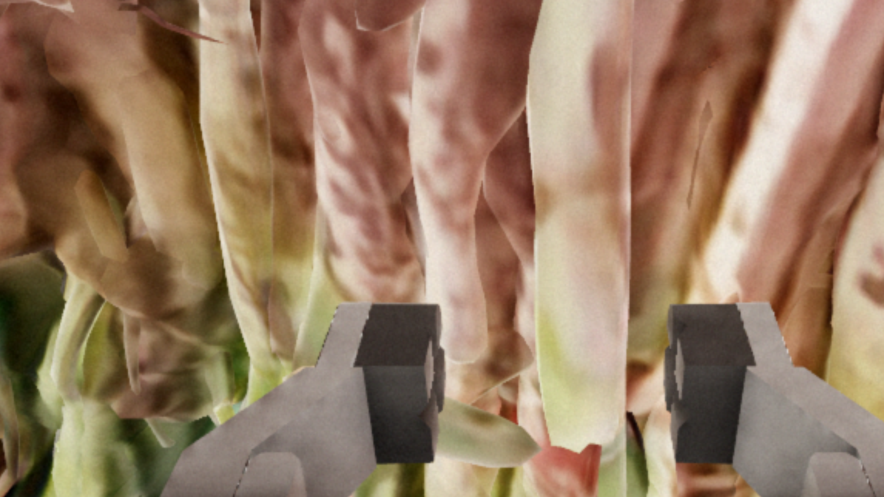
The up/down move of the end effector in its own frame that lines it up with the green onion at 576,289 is 2.3 cm down.
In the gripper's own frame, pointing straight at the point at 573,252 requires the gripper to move down.
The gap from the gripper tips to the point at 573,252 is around 4.6 cm.
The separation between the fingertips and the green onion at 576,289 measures 5.2 cm.
